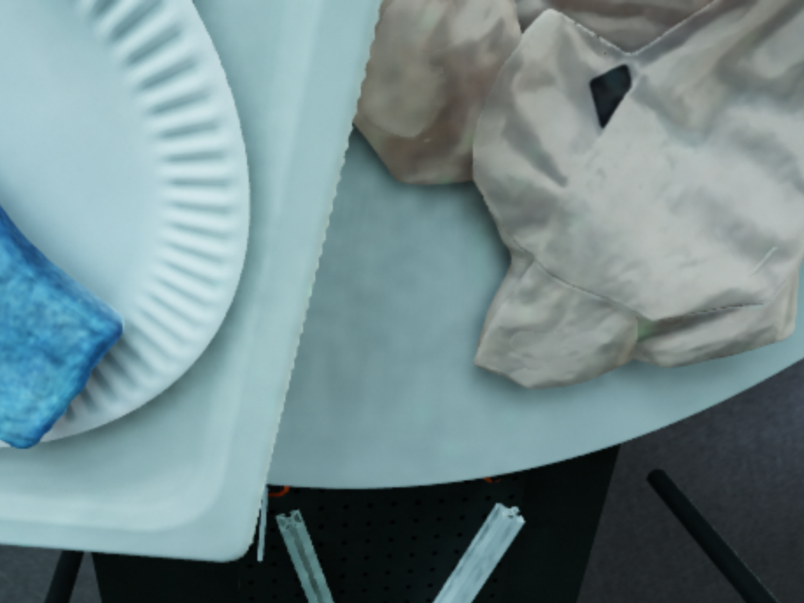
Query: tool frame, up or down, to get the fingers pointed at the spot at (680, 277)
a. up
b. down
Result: b
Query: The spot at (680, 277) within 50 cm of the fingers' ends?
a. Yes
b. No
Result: a
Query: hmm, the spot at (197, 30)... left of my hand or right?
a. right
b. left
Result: b
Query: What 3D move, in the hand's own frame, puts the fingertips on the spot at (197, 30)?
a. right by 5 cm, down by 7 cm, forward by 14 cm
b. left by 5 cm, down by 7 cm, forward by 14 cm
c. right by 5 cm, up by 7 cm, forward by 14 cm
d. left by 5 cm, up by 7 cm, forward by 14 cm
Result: d
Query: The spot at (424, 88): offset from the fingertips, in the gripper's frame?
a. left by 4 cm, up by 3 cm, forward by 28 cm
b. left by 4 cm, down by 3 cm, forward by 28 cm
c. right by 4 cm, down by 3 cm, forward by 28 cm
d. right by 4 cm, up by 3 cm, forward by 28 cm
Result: d
